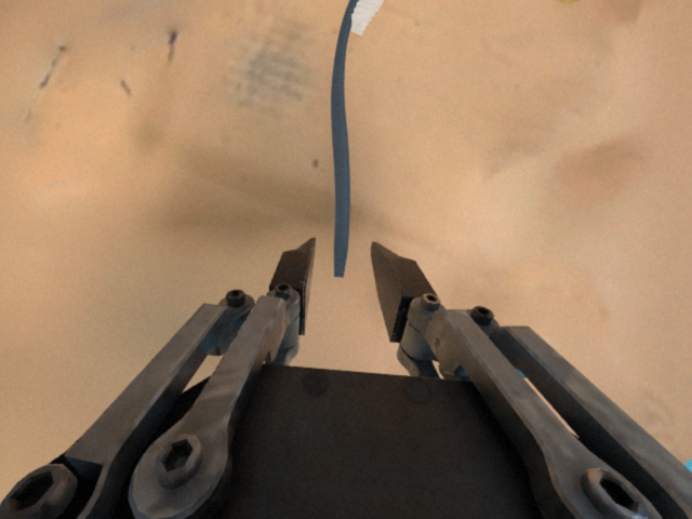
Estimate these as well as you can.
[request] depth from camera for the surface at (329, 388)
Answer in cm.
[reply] 5
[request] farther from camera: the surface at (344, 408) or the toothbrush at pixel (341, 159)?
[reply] toothbrush at pixel (341, 159)
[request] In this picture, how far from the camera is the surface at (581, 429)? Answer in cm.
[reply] 4
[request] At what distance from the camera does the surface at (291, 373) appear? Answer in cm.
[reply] 5
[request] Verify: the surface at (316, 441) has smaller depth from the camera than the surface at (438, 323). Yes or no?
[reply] Yes
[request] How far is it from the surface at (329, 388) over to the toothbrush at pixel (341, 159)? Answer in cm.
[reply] 12
